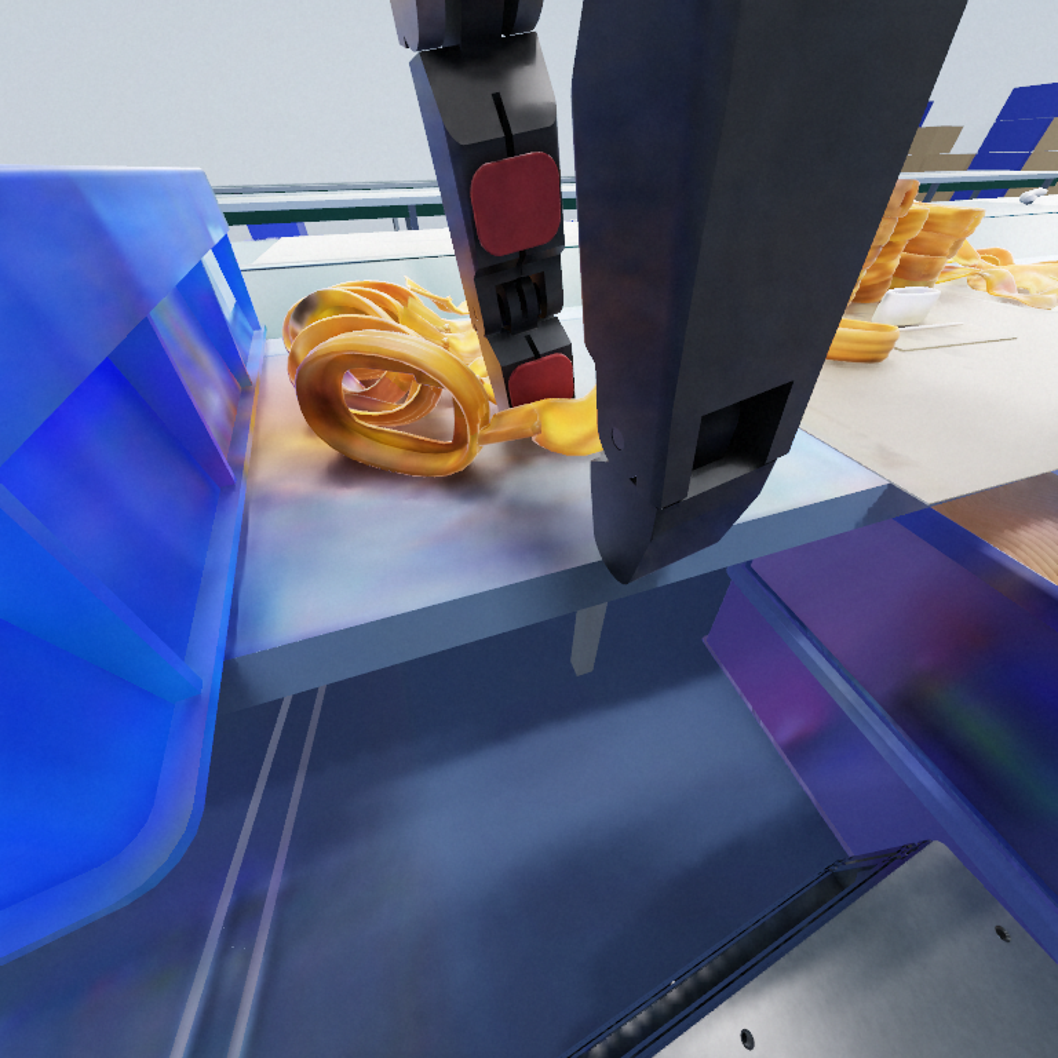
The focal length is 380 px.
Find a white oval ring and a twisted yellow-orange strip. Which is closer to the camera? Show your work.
White oval ring: at (894, 307), depth ≈ 33.8 cm
Twisted yellow-orange strip: at (562, 422), depth ≈ 19.7 cm
Compare the depths: 19.7 < 33.8
Closer to the camera: twisted yellow-orange strip
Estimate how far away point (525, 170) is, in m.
0.14
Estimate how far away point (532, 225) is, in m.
0.15
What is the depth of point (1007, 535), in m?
0.49
